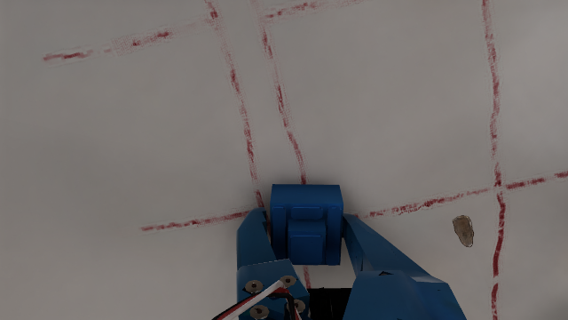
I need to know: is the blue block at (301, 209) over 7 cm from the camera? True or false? True.
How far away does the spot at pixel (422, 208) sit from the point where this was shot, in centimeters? 20.2
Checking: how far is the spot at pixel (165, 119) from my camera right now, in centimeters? 18.8
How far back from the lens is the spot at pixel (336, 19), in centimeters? 17.1
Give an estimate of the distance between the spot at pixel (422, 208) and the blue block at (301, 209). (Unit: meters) 0.064
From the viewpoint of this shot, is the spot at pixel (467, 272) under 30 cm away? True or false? True.
